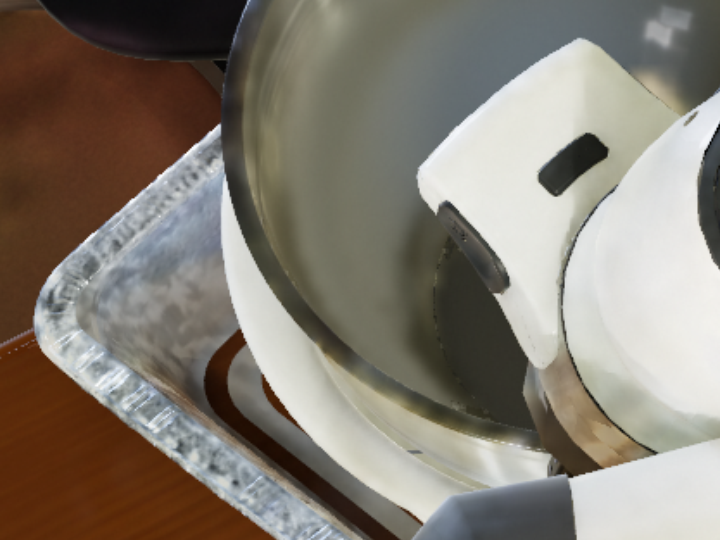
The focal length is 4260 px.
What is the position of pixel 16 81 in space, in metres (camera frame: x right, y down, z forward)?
(-0.179, -0.098, 2.225)

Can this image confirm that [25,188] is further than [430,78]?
Yes

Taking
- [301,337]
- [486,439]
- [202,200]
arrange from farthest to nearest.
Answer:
[202,200] > [301,337] > [486,439]

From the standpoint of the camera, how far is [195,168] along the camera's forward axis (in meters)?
1.582

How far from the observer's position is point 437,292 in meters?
1.536

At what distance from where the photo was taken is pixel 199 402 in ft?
5.302

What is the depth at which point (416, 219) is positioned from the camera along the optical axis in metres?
1.542

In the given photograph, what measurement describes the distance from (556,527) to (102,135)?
1177mm

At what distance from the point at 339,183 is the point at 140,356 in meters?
0.119

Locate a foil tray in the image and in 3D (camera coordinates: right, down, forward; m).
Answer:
(157, 271), at (-0.075, 0.001, 1.590)

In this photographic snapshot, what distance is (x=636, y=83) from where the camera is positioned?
119.3 centimetres

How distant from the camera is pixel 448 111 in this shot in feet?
5.078

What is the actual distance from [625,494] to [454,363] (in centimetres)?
46.2

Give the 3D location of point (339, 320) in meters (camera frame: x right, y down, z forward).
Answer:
(-0.007, 0.018, 1.493)

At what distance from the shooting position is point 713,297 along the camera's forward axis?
3.402 ft

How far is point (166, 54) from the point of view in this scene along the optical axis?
7.036 ft

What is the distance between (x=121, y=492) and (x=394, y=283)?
0.487ft

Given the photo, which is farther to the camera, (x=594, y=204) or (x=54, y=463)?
(x=54, y=463)
